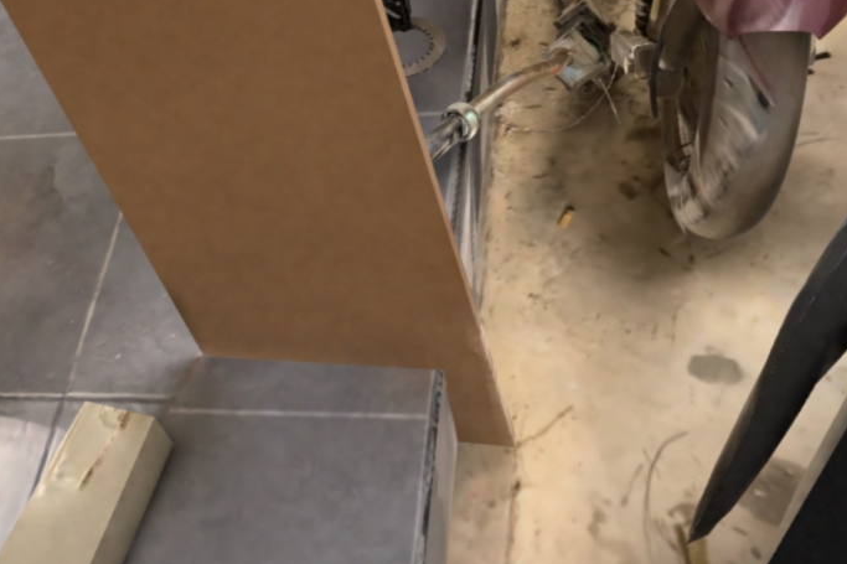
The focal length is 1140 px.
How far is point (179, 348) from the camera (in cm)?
129.4
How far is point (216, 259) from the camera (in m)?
1.102
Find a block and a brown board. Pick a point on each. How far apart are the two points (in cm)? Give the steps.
Block: at (63, 511), depth ≈ 114.3 cm
Brown board: at (213, 138), depth ≈ 94.3 cm
Offset across the image ≈ 38.0 cm
Depth offset = 114.3 - 94.3 = 20.0 cm
Distance = sqrt(offset across the image^2 + depth offset^2) = sqrt(38.0^2 + 20.0^2) = 42.9 cm
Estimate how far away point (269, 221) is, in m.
1.027
